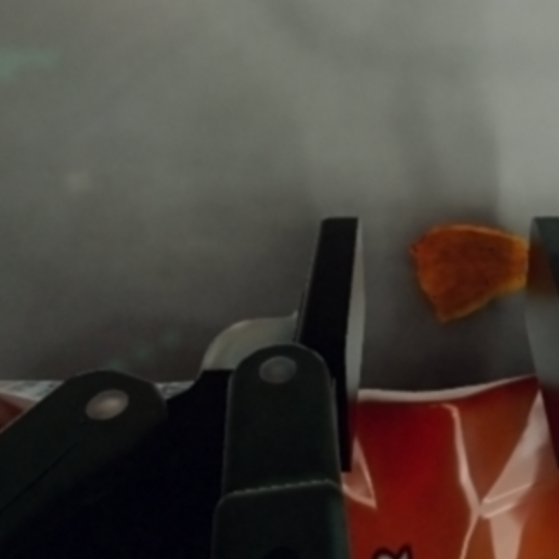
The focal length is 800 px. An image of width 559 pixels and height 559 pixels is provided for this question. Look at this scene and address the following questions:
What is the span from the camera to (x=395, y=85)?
0.139 metres

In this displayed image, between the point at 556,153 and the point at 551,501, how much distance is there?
6.0 centimetres

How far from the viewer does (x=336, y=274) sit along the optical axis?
119 mm

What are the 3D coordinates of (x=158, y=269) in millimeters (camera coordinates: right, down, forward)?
(-23, -3, 168)

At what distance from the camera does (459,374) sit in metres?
0.172

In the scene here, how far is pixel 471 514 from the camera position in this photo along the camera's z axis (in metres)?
0.134

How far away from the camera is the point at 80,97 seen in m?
0.150

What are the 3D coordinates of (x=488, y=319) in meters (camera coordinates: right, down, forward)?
(0.043, 0.008, 0.163)

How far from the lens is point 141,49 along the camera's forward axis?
143 mm

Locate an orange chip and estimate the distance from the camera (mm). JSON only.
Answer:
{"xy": [485, 270], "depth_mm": 155}

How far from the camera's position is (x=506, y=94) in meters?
0.136

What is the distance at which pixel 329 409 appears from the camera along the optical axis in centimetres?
9.2

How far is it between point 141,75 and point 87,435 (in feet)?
0.245
